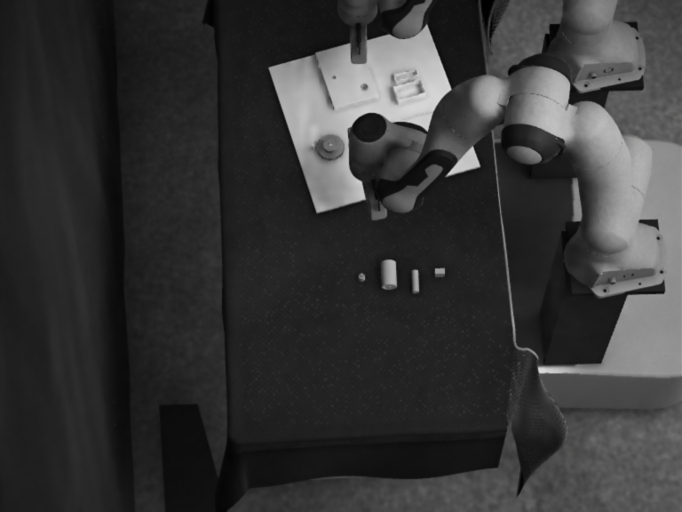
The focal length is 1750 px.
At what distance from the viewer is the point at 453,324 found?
378.5cm

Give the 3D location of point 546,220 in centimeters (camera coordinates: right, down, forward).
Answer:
(51.9, -9.1, 442.2)

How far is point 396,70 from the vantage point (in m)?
4.019

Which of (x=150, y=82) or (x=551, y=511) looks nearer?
(x=551, y=511)

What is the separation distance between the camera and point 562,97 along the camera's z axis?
3.275 metres

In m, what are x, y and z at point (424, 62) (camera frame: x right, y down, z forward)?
(0.191, -0.444, 4.027)

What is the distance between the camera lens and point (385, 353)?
12.338 feet

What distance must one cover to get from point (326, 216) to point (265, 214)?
134mm

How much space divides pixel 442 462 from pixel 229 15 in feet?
3.769

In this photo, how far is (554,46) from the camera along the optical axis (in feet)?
13.043

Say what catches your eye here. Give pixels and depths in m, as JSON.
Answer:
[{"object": "thick grey cylinder", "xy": [386, 271], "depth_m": 3.799}, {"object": "large grey gear", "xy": [321, 145], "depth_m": 3.937}]

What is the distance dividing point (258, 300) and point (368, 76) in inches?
23.41

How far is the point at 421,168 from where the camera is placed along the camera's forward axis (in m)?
3.450

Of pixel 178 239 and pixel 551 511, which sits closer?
pixel 551 511

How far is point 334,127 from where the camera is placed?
396.5 centimetres

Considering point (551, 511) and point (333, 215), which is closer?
point (333, 215)

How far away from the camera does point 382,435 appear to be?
12.096 feet

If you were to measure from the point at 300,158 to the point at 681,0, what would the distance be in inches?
63.00
